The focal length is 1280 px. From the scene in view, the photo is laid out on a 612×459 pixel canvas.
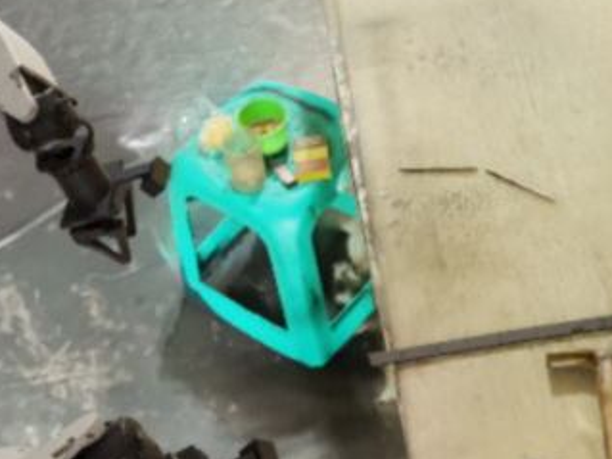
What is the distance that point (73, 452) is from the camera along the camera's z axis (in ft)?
3.326

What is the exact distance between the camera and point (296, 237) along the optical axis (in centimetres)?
212.2

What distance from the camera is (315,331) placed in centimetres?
226.2

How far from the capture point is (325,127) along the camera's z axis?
2223 mm

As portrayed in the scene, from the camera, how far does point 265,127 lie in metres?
2.205

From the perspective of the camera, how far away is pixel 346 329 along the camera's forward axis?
2.342 m

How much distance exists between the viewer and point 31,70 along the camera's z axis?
4.884 feet

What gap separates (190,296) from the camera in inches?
96.81
